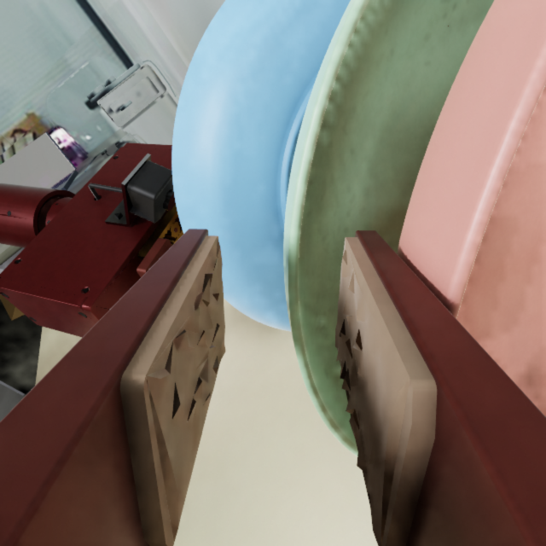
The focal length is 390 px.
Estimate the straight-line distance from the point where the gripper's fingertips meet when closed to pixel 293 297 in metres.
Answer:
0.01

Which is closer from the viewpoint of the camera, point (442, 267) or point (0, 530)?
point (0, 530)

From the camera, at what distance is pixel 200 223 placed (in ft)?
0.52

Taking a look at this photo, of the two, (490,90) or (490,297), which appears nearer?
(490,90)

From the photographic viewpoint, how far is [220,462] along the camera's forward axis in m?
0.26

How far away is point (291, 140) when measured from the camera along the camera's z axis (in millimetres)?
148

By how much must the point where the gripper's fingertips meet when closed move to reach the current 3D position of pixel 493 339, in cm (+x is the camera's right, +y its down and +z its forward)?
(5.5, 1.3, 2.8)

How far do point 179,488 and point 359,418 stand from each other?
0.02 meters

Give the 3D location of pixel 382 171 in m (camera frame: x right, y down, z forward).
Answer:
(0.031, -0.029, 0.110)

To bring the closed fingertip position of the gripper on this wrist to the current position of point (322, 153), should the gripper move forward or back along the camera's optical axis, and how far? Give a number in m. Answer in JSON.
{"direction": "forward", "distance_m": 0.024}

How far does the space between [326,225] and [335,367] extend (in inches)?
1.83

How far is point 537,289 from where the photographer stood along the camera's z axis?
0.10 m

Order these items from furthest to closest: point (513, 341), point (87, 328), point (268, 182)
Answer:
point (87, 328) → point (268, 182) → point (513, 341)

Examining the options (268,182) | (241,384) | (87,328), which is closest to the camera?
(268,182)

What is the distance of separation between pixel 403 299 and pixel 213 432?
0.27 meters

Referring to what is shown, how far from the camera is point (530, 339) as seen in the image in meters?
0.11

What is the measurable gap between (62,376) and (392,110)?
0.338 ft

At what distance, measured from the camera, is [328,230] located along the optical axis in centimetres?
10.6

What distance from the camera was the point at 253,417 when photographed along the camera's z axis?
0.880 feet

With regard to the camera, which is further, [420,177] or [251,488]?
[251,488]

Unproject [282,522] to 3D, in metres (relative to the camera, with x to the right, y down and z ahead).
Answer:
(0.005, 0.136, 0.210)

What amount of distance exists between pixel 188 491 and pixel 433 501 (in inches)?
10.47

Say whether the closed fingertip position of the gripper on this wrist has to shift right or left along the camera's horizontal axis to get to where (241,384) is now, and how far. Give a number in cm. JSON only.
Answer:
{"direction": "left", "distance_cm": 2.5}

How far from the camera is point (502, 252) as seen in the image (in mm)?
87

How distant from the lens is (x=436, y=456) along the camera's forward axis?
0.03 metres

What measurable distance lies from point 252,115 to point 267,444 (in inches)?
7.81

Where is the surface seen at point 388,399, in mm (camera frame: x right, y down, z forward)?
(11, 12, 36)
